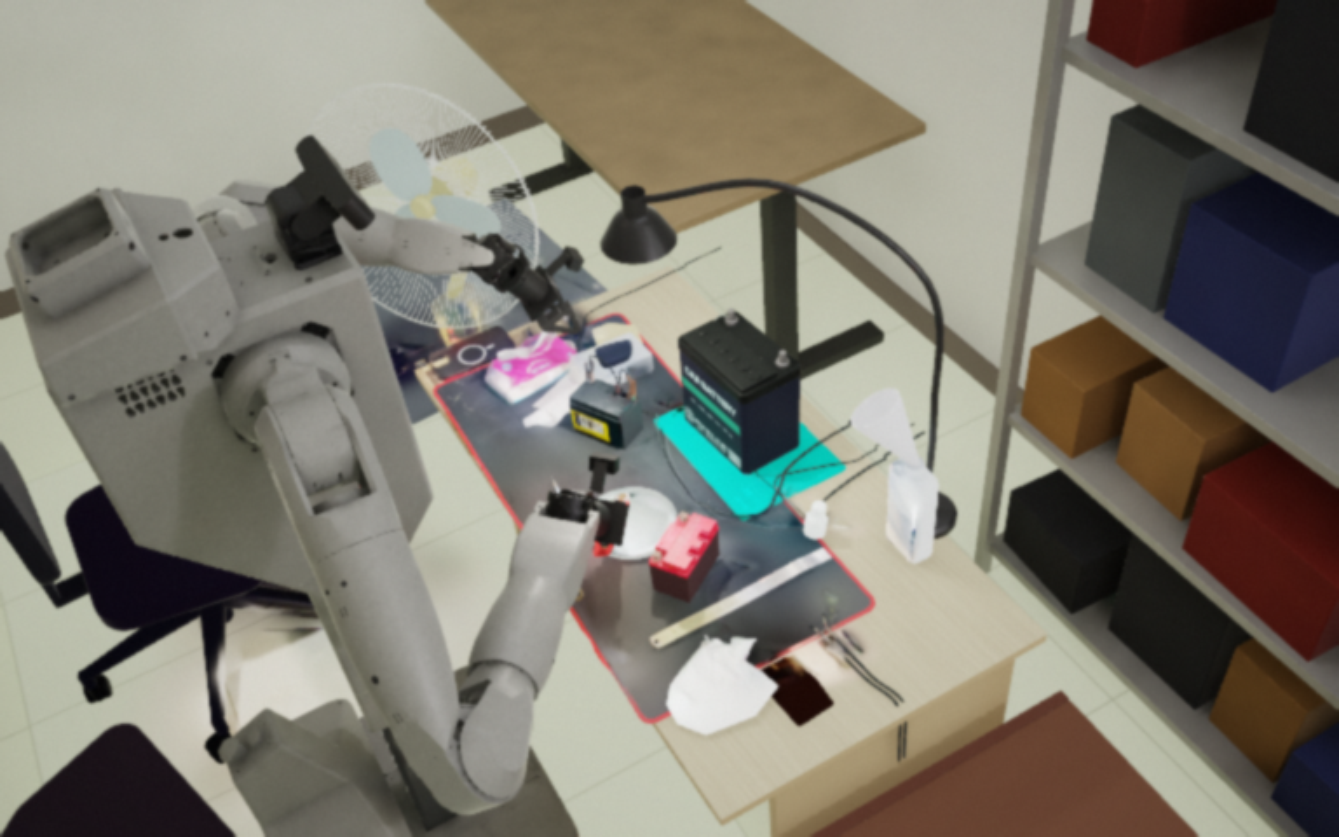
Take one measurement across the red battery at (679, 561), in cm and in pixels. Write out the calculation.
Physical span ≈ 14.1 cm
Opposite edges: (661, 592), (707, 518)
Span in the image = √((707 − 661)² + (592 − 518)²) = 87 px
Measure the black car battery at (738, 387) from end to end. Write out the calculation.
Physical span ≈ 28.6 cm
Opposite edges: (684, 333), (798, 446)
Span in the image = √((798 − 684)² + (446 − 333)²) = 161 px
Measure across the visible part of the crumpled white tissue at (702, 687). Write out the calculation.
Physical span ≈ 14.3 cm
Opposite edges: (666, 704), (753, 665)
Span in the image = √((753 − 666)² + (704 − 665)²) = 95 px
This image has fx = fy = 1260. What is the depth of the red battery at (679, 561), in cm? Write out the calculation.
Distance from the camera = focal length × physical span ÷ span in the image = 1260 × 14.1 ÷ 87 = 204.2 cm
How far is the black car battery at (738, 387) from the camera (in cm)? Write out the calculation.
Distance from the camera = focal length × physical span ÷ span in the image = 1260 × 28.6 ÷ 161 = 223.8 cm
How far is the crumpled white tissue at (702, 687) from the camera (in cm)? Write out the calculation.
Distance from the camera = focal length × physical span ÷ span in the image = 1260 × 14.3 ÷ 95 = 189.7 cm
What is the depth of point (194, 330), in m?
1.444
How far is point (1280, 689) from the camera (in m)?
2.318
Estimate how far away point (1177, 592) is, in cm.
246.4
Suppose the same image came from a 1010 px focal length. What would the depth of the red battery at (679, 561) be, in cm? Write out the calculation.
Distance from the camera = focal length × physical span ÷ span in the image = 1010 × 14.1 ÷ 87 = 163.7 cm
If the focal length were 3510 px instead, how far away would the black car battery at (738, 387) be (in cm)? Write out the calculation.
Distance from the camera = focal length × physical span ÷ span in the image = 3510 × 28.6 ÷ 161 = 623.5 cm
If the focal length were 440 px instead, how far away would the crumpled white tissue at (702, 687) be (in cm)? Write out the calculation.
Distance from the camera = focal length × physical span ÷ span in the image = 440 × 14.3 ÷ 95 = 66.2 cm
